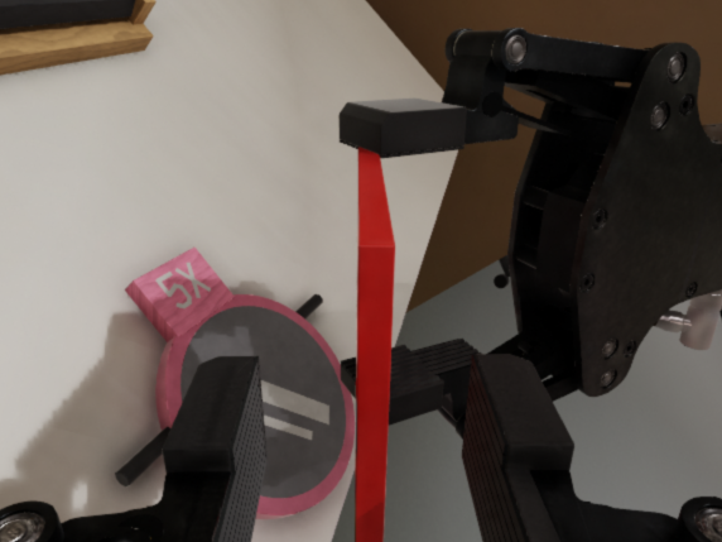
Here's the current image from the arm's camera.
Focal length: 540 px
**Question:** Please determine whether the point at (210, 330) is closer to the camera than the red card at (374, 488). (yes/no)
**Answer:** No

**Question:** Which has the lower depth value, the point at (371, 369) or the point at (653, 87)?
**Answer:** The point at (371, 369)

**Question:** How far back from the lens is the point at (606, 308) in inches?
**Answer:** 5.5 inches

